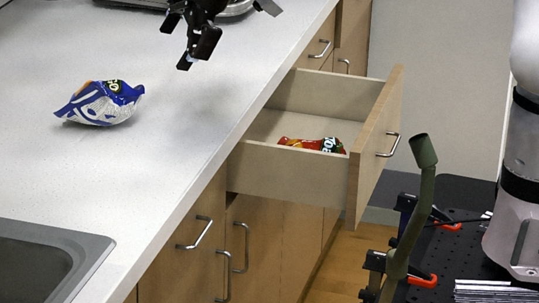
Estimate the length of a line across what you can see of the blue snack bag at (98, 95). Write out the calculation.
True size ≈ 7.3 cm
Endpoints: (96, 124), (100, 80)
Size in pixels = √((100 - 96)² + (124 - 80)²) = 44 px
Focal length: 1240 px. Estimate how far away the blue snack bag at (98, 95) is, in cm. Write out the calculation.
Distance from the camera = focal length · true size / size in pixels = 1240 · 7.3 / 44 = 205.7 cm
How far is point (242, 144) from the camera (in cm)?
219.0
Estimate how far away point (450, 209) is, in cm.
201.8
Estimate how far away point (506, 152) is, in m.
1.751
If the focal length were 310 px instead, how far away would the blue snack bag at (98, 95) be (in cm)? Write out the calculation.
Distance from the camera = focal length · true size / size in pixels = 310 · 7.3 / 44 = 51.4 cm
